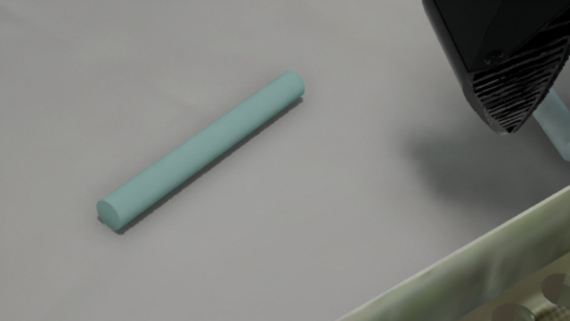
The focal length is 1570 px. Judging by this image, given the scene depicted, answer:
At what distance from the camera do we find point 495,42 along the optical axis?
347mm

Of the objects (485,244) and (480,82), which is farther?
(480,82)

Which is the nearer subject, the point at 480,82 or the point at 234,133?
the point at 480,82

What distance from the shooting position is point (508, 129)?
1.319 feet

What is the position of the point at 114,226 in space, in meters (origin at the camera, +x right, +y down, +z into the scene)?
(-0.042, 0.016, 0.386)

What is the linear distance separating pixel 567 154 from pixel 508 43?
0.07 meters

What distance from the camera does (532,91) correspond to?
376mm

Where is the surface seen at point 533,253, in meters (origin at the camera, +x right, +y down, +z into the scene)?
(0.049, 0.018, 0.306)

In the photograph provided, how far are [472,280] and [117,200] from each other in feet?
0.38

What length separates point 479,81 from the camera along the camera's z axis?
0.36 metres

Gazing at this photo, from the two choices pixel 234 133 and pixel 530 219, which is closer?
pixel 530 219

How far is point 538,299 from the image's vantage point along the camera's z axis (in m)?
0.31

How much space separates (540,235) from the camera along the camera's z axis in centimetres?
30.4

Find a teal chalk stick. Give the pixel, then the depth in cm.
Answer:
(124, 196), 38.4 cm

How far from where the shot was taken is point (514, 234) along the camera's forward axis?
296 millimetres

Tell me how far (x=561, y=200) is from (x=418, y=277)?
0.123 ft

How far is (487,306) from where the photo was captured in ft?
1.00
